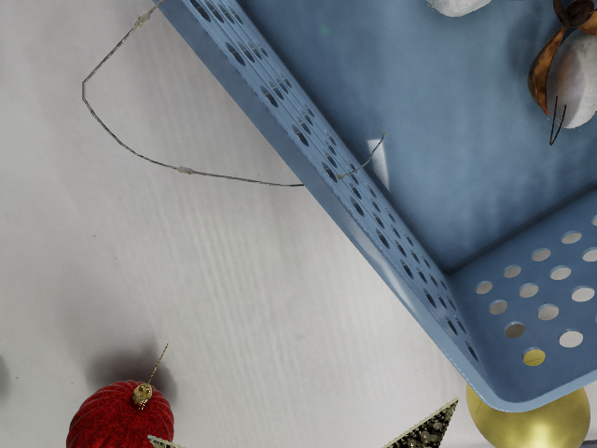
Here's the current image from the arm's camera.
Query: Distance of the gold star tree topper located at (433, 430) from the lens? Round it.
Result: Roughly 8 cm
Query: What's the depth of the spot at pixel (69, 58) in this frame? Round it.
Result: Roughly 19 cm
Query: How far is the spot at pixel (547, 18) from where the picture was taken? Round it.
Result: Roughly 17 cm
Query: Depth reading at the spot at pixel (339, 233)? Round it.
Result: Roughly 22 cm
Query: Checking: how far is the spot at pixel (507, 73) from my camera right now? Round it.
Result: Roughly 18 cm
